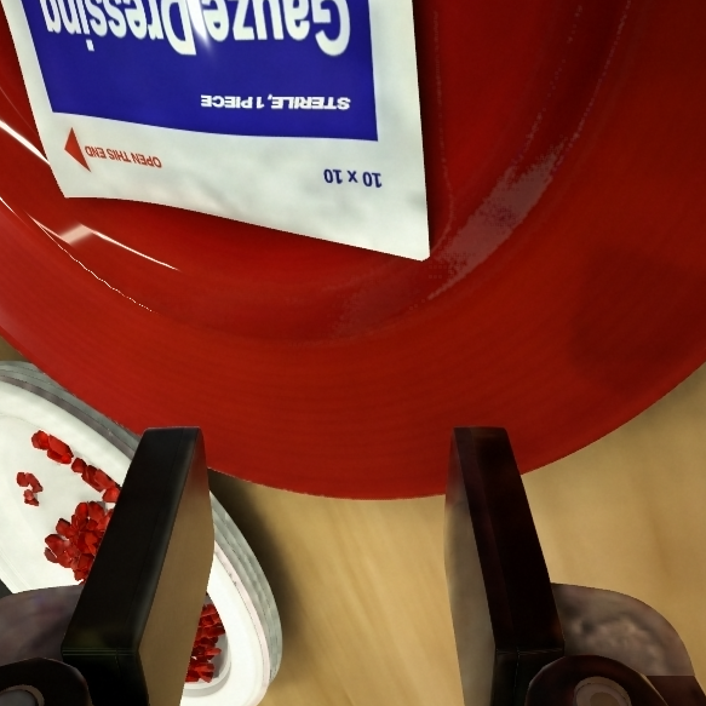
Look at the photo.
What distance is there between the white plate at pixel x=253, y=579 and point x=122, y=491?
Looks like 16.6 centimeters.

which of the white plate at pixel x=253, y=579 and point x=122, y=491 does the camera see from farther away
The farther one is the white plate at pixel x=253, y=579.

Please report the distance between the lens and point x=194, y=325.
The depth is 20.2 centimeters.

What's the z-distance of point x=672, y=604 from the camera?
Estimated at 18.6 centimeters.

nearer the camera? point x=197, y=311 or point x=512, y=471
Going with point x=512, y=471.

